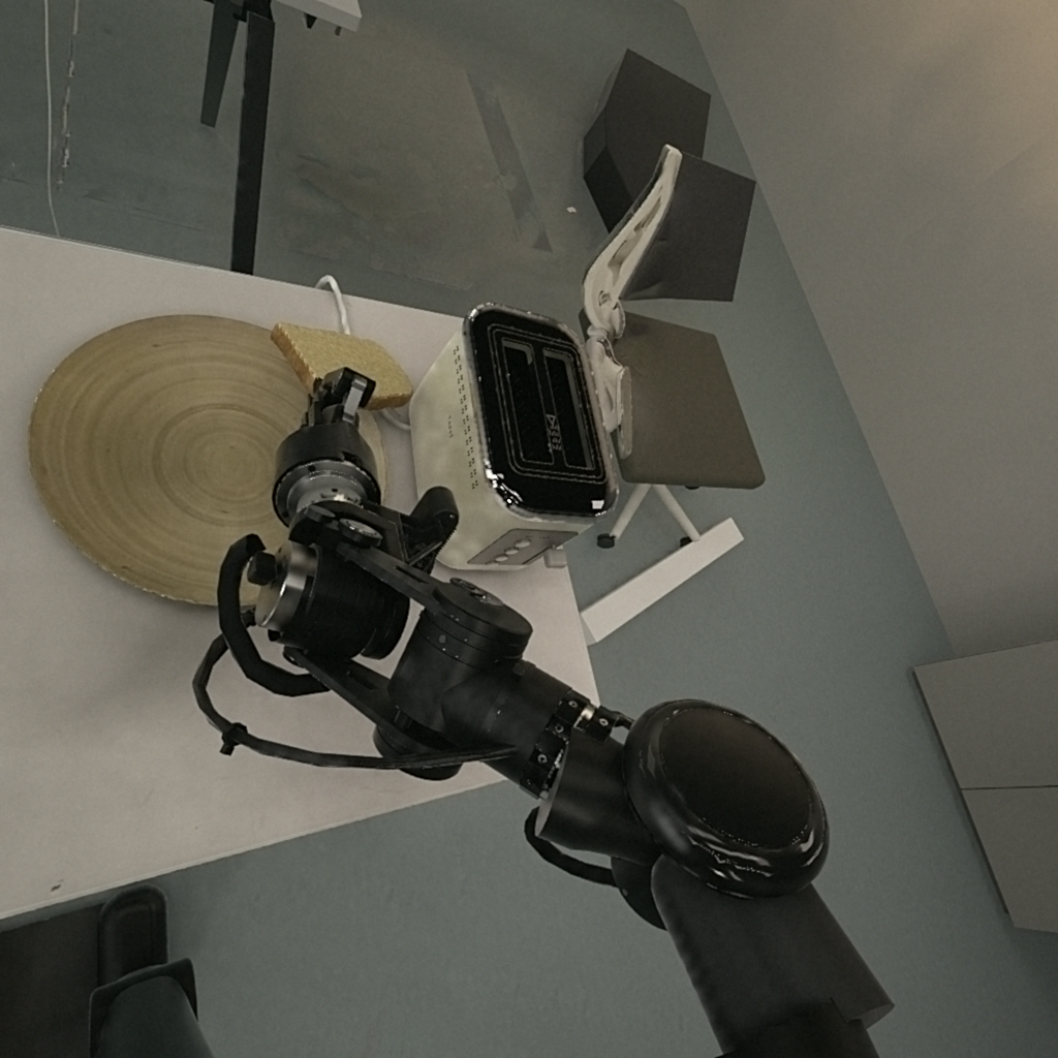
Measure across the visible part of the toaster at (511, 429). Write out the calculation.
True size: about 27.5 cm
Edges: (498, 303), (526, 566)
Apparent size = sqrt((526 - 498)^2 + (566 - 303)^2) = 264 px
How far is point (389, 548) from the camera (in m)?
0.399
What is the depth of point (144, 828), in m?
0.466
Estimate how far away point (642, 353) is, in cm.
149.9
